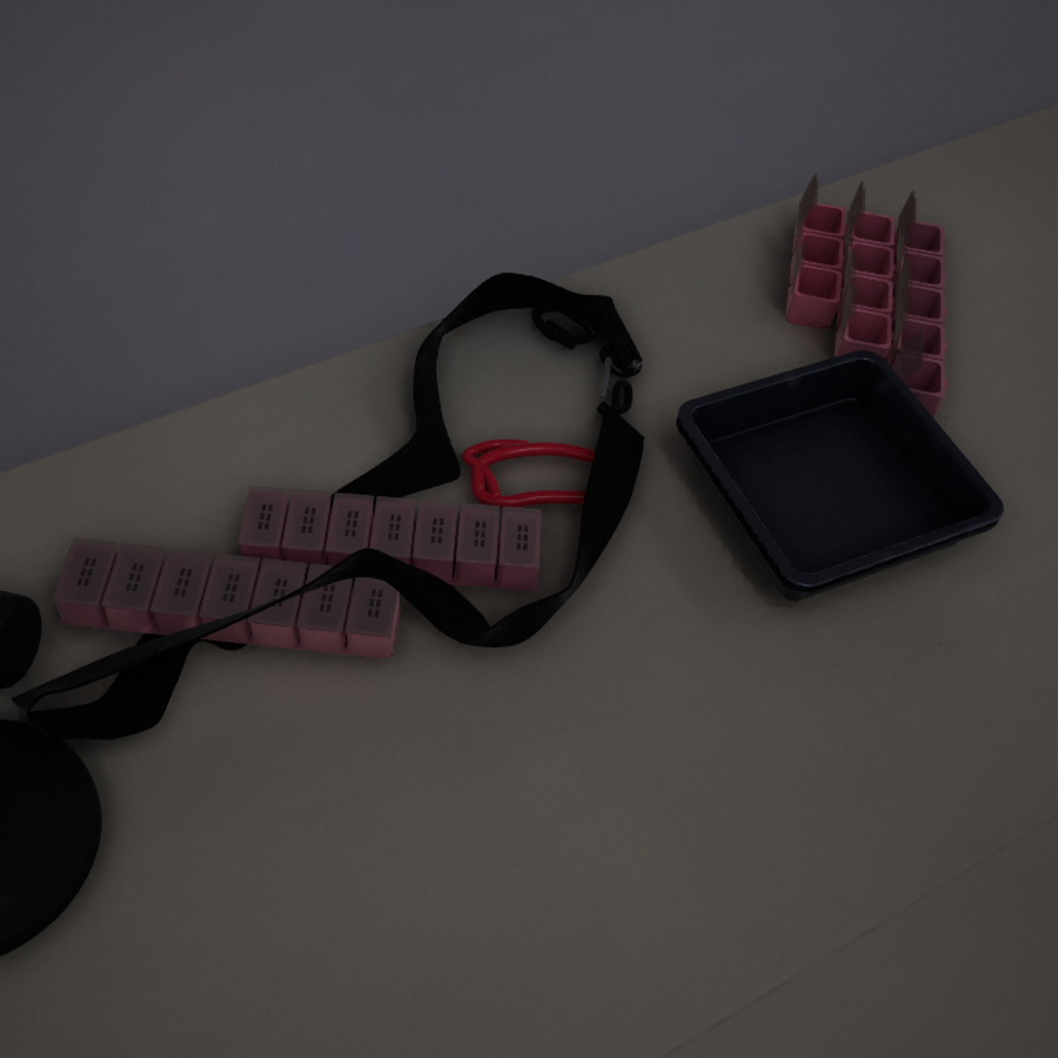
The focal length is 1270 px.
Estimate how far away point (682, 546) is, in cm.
58.5
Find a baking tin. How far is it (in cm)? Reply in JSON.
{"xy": [889, 464], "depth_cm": 61.5}
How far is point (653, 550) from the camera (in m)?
0.582
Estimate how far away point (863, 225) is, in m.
0.717
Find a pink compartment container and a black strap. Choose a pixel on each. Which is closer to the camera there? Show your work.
Pink compartment container: at (896, 277), depth: about 68.8 cm
Black strap: at (139, 670), depth: about 52.4 cm
Depths: 52.4 < 68.8
Closer: black strap
